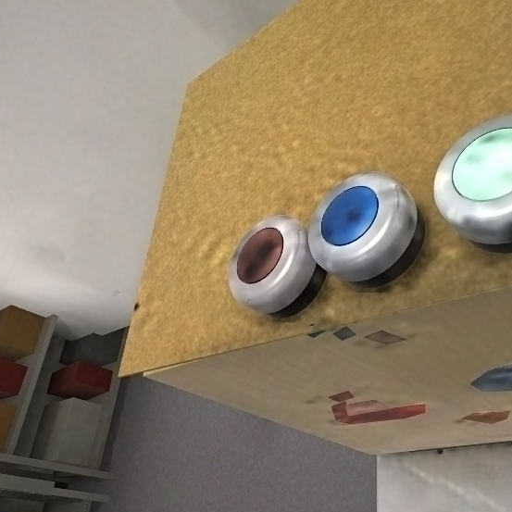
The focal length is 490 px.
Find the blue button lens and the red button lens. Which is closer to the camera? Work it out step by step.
Blue button lens: pixel (341, 228), depth ≈ 30.6 cm
Red button lens: pixel (250, 270), depth ≈ 34.7 cm
Compare the depths: 30.6 < 34.7
Closer: blue button lens
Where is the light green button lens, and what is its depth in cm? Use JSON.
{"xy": [485, 170], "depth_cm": 25.6}
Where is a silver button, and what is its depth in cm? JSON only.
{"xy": [483, 227], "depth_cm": 25.0}
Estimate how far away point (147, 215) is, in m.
1.694
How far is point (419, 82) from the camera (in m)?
0.380
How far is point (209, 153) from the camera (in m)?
0.556
